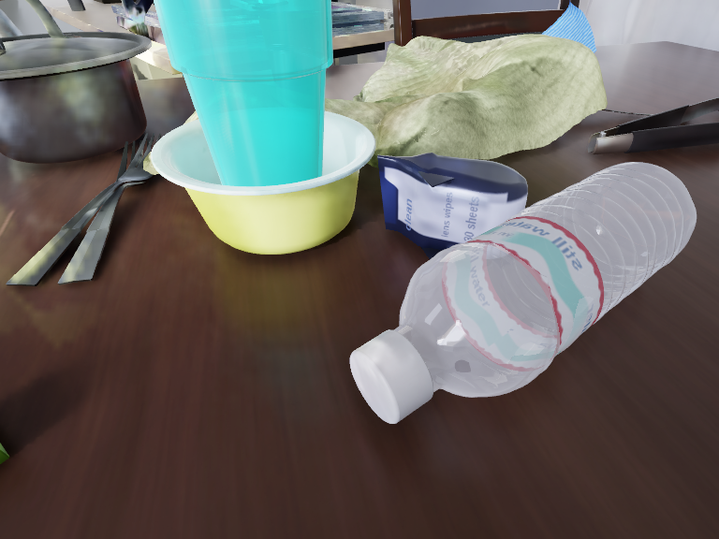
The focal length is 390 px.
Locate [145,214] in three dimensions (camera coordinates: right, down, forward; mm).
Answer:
(-160, -41, 301)

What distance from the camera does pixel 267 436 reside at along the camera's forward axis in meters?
0.160

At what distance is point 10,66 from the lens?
0.316 m

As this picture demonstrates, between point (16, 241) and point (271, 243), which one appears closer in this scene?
point (271, 243)

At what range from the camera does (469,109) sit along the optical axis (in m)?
0.295

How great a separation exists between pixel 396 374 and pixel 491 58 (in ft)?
1.155

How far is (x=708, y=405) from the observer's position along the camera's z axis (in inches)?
6.27

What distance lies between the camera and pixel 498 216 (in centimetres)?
21.7

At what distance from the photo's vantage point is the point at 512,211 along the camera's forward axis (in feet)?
0.713

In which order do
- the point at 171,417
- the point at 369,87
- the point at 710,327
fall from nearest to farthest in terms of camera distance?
the point at 171,417, the point at 710,327, the point at 369,87

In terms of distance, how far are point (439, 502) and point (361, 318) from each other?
0.095 meters

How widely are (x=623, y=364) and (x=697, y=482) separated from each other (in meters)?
0.053

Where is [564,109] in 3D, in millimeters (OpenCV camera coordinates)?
(184, -144, 337)

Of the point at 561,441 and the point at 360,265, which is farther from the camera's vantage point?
the point at 360,265

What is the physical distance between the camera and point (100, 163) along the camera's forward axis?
1.240 ft

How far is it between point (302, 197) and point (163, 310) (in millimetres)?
99

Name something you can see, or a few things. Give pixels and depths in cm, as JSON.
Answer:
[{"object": "clear plastic bottle", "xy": [503, 317], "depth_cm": 13.0}, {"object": "yellow bowl", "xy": [297, 210], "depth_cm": 22.2}, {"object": "metal cutlery", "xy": [75, 224], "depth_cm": 27.7}]

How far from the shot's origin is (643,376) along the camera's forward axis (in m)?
0.172
